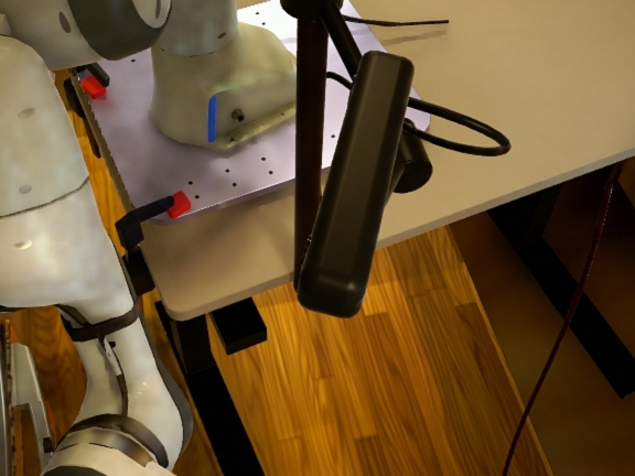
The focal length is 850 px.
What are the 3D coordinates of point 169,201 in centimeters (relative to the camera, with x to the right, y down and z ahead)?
(-18.1, -4.5, 103.8)

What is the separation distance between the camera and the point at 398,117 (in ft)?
1.552

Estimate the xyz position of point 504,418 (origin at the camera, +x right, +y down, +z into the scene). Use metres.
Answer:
(0.436, 0.420, 1.982)

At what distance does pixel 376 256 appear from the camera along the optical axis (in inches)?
88.35

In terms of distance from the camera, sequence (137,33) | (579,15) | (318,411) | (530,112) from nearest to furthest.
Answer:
(137,33) → (530,112) → (579,15) → (318,411)

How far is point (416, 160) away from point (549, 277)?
1578 mm

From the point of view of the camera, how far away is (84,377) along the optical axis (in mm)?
2019

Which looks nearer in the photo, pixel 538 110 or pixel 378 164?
pixel 378 164

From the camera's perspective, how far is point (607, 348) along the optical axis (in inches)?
79.18

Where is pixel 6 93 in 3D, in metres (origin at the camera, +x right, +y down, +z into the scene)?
(-0.198, -0.092, 0.542)

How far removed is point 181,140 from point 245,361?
3.378 ft

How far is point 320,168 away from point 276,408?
4.033 ft

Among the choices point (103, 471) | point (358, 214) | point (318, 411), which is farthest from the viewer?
point (318, 411)

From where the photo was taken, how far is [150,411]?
0.734 m

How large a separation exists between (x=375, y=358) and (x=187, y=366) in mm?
458

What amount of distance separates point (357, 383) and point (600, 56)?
103.2 centimetres

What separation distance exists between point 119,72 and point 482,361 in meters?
1.225

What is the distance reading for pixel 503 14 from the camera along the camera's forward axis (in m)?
1.317

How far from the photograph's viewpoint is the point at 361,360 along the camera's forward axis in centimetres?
206.1

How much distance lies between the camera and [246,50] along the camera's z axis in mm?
1067

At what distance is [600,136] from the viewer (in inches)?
46.06

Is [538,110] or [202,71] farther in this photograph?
[538,110]

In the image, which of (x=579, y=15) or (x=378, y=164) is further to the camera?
(x=579, y=15)
